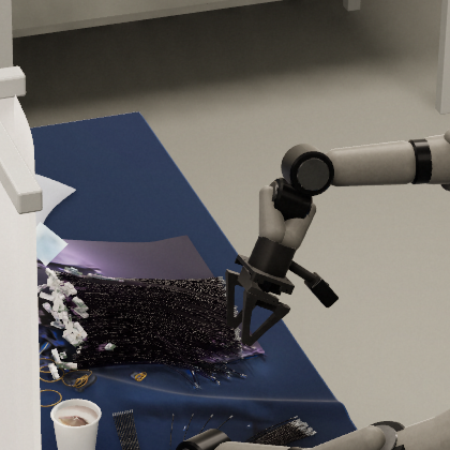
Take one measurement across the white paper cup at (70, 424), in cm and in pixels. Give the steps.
Actual size ~ 6.4 cm
Opposite edges: (53, 424), (98, 424)
Size in the image = 98 - 53 = 45 px
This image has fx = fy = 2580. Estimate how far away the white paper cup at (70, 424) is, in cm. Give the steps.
Distance = focal length * actual size / size in the image = 2580 * 6.4 / 45 = 366.9 cm
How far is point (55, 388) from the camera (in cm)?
390.6
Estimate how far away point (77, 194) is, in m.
4.406
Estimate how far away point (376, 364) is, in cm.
531.8
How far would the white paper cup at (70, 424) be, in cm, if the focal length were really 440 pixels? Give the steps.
Distance = focal length * actual size / size in the image = 440 * 6.4 / 45 = 62.6 cm
